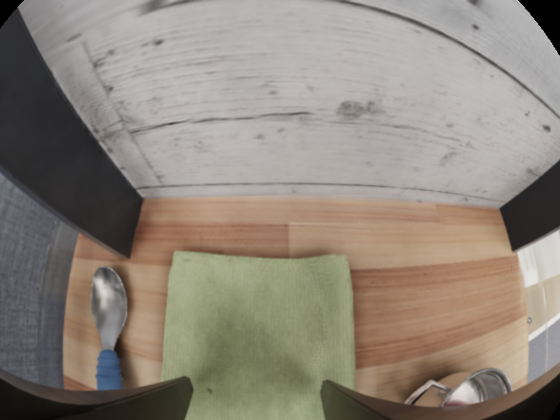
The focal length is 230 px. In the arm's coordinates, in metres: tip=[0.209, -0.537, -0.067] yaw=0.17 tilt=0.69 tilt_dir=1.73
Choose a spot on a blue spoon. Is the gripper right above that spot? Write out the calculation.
Blue spoon: at (114, 302)
Going straight down, the gripper lands at: (256, 383)
Offset right in the image ~ -0.094 m
Offset up in the image ~ 0.038 m
Image right, in the arm's axes = (cos(yaw), sin(yaw)) = (cos(0.17), sin(0.17)) = (0.986, 0.169)
Image up, in the arm's axes = (-sin(yaw), cos(yaw)) = (-0.169, 0.986)
Move = offset right * image right + offset up * image up = -0.094 * (0.986, 0.169) + 0.038 * (-0.169, 0.986) = (-0.099, 0.022) m
Target = tip + move = (0.209, -0.537) + (-0.099, 0.022) = (0.110, -0.515) m
Distance to move = sqrt((-0.099)**2 + 0.022**2) = 0.101 m
Lined up (within 0.02 m)? 0.101 >= 0.02, so no
